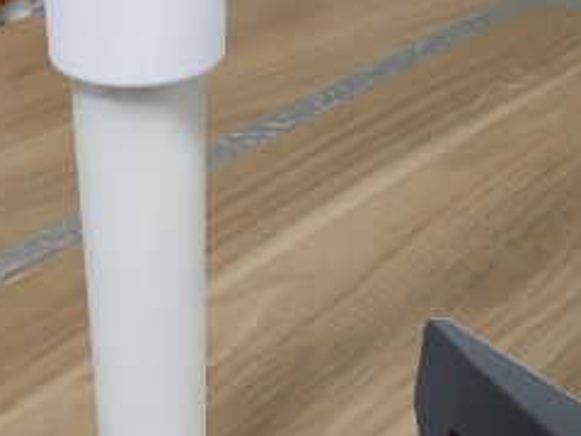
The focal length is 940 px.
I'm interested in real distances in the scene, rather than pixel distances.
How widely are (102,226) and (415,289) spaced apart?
0.25 meters

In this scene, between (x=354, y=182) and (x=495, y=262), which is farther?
(x=354, y=182)

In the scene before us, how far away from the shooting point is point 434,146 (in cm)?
52.7

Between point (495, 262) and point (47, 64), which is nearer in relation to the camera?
point (495, 262)

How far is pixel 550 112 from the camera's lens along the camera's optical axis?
570mm

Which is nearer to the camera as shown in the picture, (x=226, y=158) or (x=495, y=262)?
(x=495, y=262)

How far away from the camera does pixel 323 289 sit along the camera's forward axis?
40.8cm

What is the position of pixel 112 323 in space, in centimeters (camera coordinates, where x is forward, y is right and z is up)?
(19.5, -3.7, -2.2)

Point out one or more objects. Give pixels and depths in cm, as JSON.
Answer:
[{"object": "white connector", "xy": [105, 20], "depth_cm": 15.5}]

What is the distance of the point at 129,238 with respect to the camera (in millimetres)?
182

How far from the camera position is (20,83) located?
1.905 ft

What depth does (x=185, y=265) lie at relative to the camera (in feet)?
0.62

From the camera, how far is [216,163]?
50.0cm

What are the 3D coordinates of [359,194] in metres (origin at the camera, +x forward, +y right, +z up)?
(0.478, 0.034, 0.012)

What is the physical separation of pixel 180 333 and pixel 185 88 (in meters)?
0.06

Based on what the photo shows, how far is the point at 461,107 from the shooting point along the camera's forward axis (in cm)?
57.2

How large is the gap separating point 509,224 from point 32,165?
0.802 ft

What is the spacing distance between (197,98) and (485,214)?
0.31 meters
